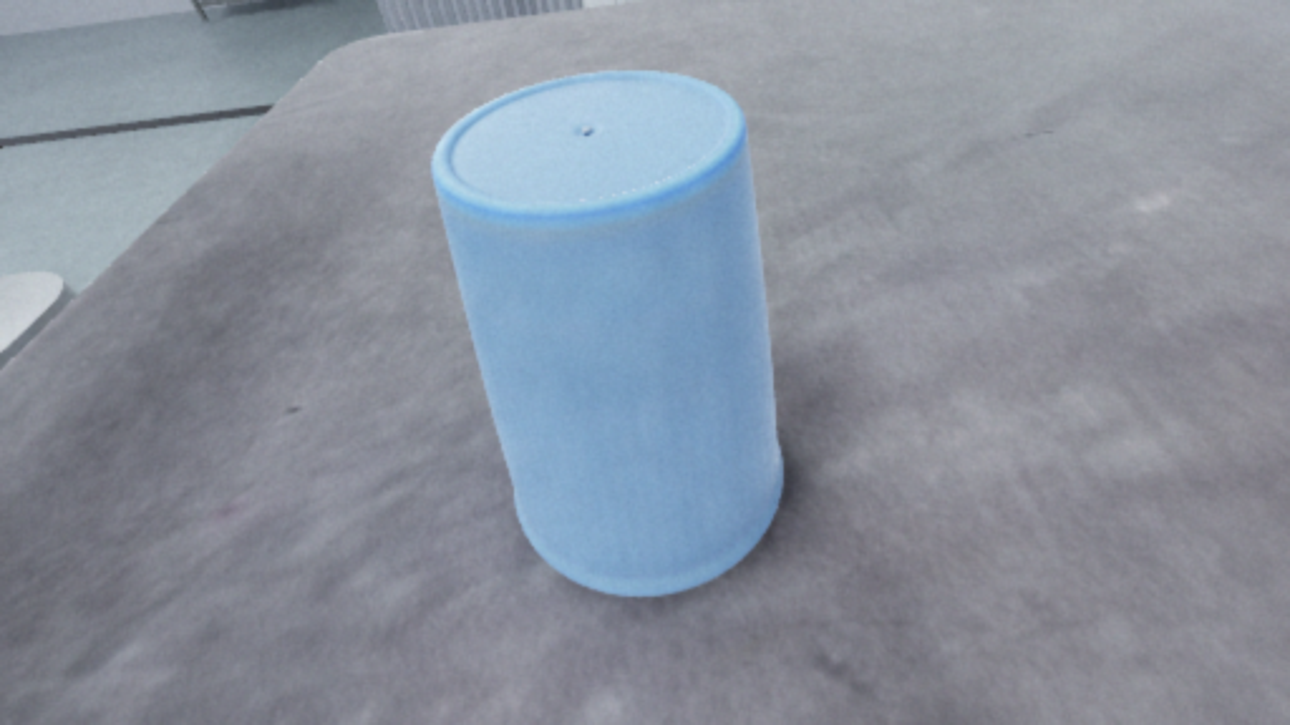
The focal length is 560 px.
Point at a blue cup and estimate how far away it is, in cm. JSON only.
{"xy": [605, 263], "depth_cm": 8.6}
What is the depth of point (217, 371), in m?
0.229
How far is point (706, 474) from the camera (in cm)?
12.3
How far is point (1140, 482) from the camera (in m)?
0.157
